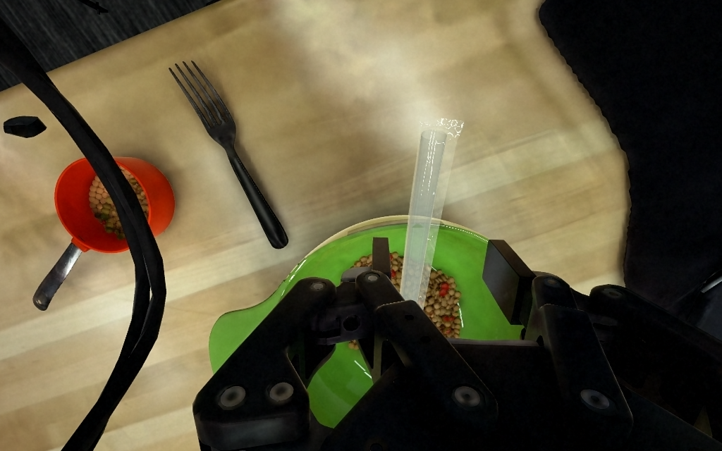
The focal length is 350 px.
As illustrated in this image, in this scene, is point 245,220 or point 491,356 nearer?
point 491,356

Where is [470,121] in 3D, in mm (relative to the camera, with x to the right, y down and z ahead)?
(88, -84, 279)

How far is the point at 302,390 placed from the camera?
0.247 ft

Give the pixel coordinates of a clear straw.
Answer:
(419, 240)

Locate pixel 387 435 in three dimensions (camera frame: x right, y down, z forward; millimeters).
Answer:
(5, 41, 68)

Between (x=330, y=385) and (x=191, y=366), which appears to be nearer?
(x=330, y=385)

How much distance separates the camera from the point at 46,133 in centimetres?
28.5

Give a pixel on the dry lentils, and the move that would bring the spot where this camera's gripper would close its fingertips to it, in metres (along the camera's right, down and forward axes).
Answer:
[96, 189], offset (-0.251, -0.045, 0.113)

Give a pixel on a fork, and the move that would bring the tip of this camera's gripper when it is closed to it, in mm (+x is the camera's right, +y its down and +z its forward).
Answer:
(228, 143), offset (-142, -81, 107)

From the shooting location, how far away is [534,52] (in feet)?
0.879

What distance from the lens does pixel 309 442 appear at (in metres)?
0.074

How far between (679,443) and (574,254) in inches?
10.46

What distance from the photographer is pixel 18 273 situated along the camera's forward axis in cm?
31.1

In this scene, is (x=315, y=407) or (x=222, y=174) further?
(x=222, y=174)

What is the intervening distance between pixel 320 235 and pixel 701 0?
31.9 cm

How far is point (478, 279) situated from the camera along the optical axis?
0.915 feet

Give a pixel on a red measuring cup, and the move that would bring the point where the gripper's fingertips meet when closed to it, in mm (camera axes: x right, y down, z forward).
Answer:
(71, 206), offset (-262, -30, 101)

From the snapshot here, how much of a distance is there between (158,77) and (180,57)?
0.023 m

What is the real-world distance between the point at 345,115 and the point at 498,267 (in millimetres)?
182

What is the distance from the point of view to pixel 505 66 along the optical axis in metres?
0.270

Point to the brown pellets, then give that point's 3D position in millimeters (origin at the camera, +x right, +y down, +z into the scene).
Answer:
[446,297], at (72, 61, 294)

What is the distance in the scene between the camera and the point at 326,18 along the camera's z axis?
264 millimetres
